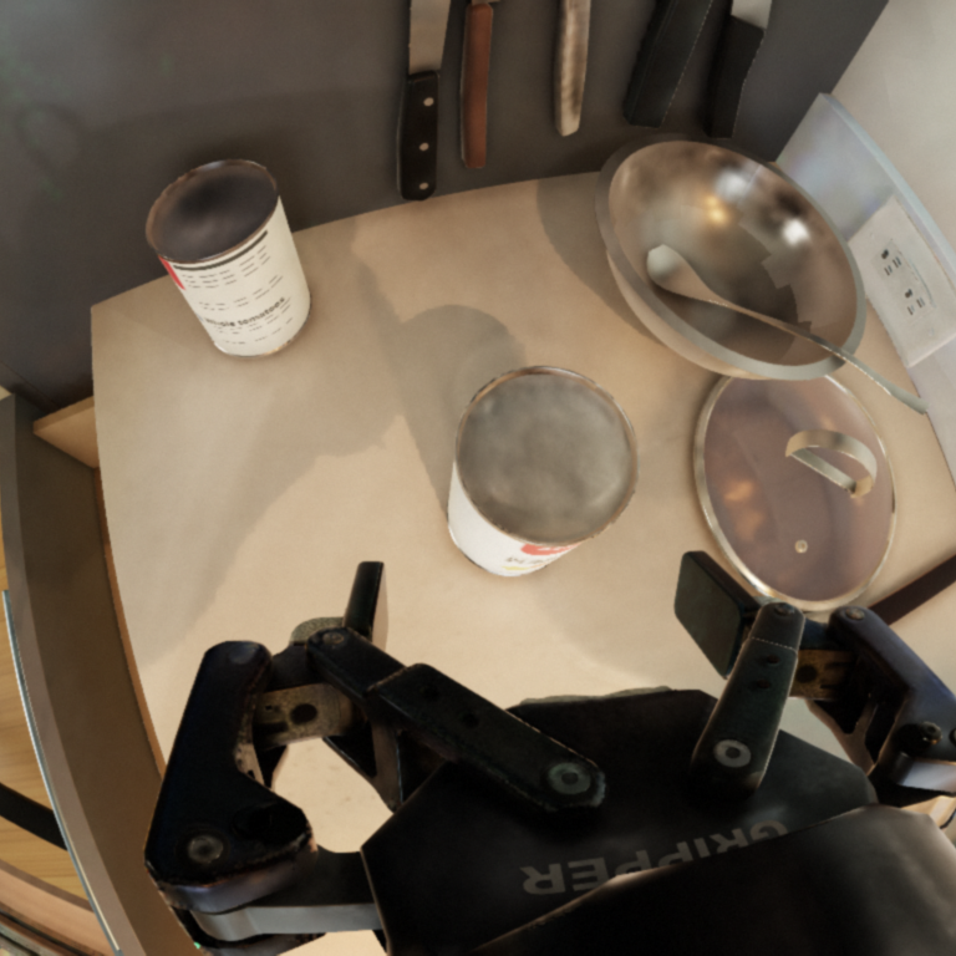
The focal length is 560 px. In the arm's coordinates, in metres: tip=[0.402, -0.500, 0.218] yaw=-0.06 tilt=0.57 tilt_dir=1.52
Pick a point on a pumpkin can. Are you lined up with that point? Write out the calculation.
Pumpkin can: at (565, 436)
Where the gripper would land: (485, 598)
Offset right in the picture ≈ 0.025 m
Offset up in the picture ≈ 0.058 m
Picture right, in the arm's axes = (cos(yaw), sin(yaw)) = (cos(-0.06), sin(-0.06)) = (0.998, -0.060)
Picture up, in the arm's axes = (-sin(yaw), cos(yaw)) = (0.060, 0.998)
Move = offset right · picture right + offset up · picture up = 0.025 · (0.998, -0.060) + 0.058 · (0.060, 0.998) = (0.028, 0.056) m
Target = tip + move = (0.402, -0.500) + (0.028, 0.056) = (0.430, -0.444) m
Length of the move = √(0.028² + 0.056²) = 0.063 m
Lined up (within 0.02 m)? 0.063 ≥ 0.02, so no
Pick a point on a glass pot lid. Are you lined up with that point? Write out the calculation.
Glass pot lid: at (778, 523)
Where the gripper would land: (485, 598)
Offset right in the picture ≈ 0.185 m
Offset up in the picture ≈ 0.035 m
Picture right, in the arm's axes = (cos(yaw), sin(yaw)) = (cos(-0.06), sin(-0.06)) = (0.998, -0.060)
Picture up, in the arm's axes = (-sin(yaw), cos(yaw)) = (0.060, 0.998)
Move = offset right · picture right + offset up · picture up = 0.185 · (0.998, -0.060) + 0.035 · (0.060, 0.998) = (0.187, 0.024) m
Target = tip + move = (0.402, -0.500) + (0.187, 0.024) = (0.589, -0.476) m
Length of the move = √(0.187² + 0.024²) = 0.189 m
Lined up (within 0.02 m)? 0.189 ≥ 0.02, so no
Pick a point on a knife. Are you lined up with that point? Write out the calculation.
Knife: at (728, 51)
Where the gripper would land: (485, 598)
Offset right in the picture ≈ 0.171 m
Offset up in the picture ≈ 0.337 m
Picture right, in the arm's axes = (cos(yaw), sin(yaw)) = (cos(-0.06), sin(-0.06)) = (0.998, -0.060)
Picture up, in the arm's axes = (-sin(yaw), cos(yaw)) = (0.060, 0.998)
Move = offset right · picture right + offset up · picture up = 0.171 · (0.998, -0.060) + 0.337 · (0.060, 0.998) = (0.191, 0.326) m
Target = tip + move = (0.402, -0.500) + (0.191, 0.326) = (0.593, -0.174) m
Length of the move = √(0.191² + 0.326²) = 0.378 m
Lined up (within 0.02 m)? 0.378 ≥ 0.02, so no
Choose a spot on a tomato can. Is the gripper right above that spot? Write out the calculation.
Tomato can: at (238, 255)
Where the gripper would land: (485, 598)
Offset right in the picture ≈ -0.128 m
Offset up in the picture ≈ 0.160 m
Picture right, in the arm's axes = (cos(yaw), sin(yaw)) = (cos(-0.06), sin(-0.06)) = (0.998, -0.060)
Picture up, in the arm's axes = (-sin(yaw), cos(yaw)) = (0.060, 0.998)
Move = offset right · picture right + offset up · picture up = -0.128 · (0.998, -0.060) + 0.160 · (0.060, 0.998) = (-0.118, 0.167) m
Target = tip + move = (0.402, -0.500) + (-0.118, 0.167) = (0.284, -0.333) m
Length of the move = √((-0.118)² + 0.167²) = 0.204 m
Lined up (within 0.02 m)? 0.204 ≥ 0.02, so no
